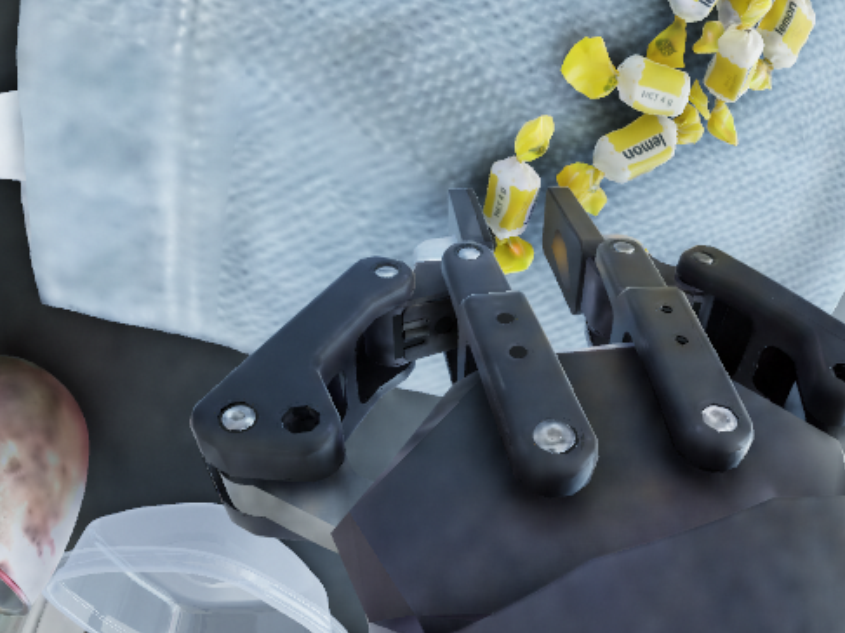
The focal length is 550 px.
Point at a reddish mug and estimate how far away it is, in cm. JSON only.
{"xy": [9, 519], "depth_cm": 14.9}
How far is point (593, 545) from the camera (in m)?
0.058
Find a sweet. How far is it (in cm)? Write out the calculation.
Location: (517, 202)
Edges: (486, 188), (537, 196)
Size in pixels = √((537 - 486)² + (196 - 188)²) = 52 px
True size ≈ 1.5 cm
Depth = focal length × true size / size in pixels = 550 × 1.5 / 52 = 15.9 cm
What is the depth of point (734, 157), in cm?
16.3
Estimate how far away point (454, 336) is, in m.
0.120
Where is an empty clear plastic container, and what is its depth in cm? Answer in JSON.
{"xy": [219, 586], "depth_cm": 30.8}
